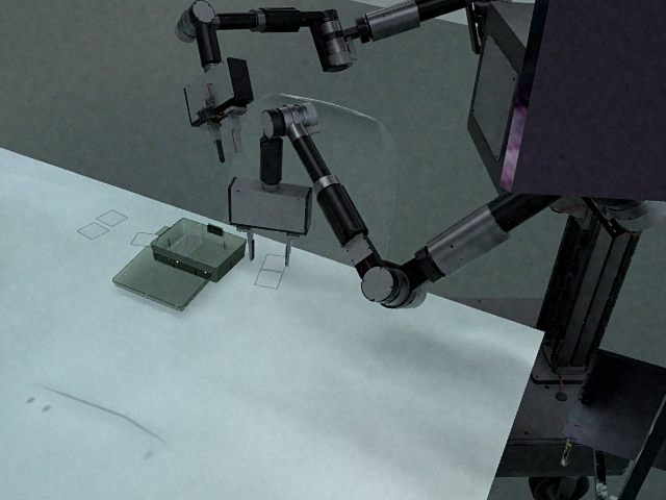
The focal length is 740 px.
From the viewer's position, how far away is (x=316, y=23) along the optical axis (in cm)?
169.0

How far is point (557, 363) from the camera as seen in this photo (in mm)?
1754

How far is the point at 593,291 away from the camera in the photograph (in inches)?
65.44

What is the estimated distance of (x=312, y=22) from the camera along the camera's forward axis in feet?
5.56

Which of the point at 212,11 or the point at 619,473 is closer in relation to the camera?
the point at 212,11

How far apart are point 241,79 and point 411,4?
51.0cm

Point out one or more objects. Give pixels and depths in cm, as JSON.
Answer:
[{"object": "clear long divider", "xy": [264, 276], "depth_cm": 149.6}]

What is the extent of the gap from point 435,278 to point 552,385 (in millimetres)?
788

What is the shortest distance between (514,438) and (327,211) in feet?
2.57

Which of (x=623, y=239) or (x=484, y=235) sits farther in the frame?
(x=623, y=239)

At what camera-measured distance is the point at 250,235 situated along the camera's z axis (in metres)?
1.44

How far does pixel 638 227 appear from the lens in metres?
1.12

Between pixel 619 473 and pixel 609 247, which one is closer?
pixel 609 247

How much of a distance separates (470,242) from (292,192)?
38.1 cm

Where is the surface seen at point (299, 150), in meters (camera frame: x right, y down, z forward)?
(-0.059, -0.172, 1.275)

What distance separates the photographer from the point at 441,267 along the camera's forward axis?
1158mm

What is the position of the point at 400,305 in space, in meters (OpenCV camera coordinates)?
(0.110, 0.091, 1.203)

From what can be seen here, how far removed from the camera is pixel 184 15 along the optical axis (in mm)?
1490
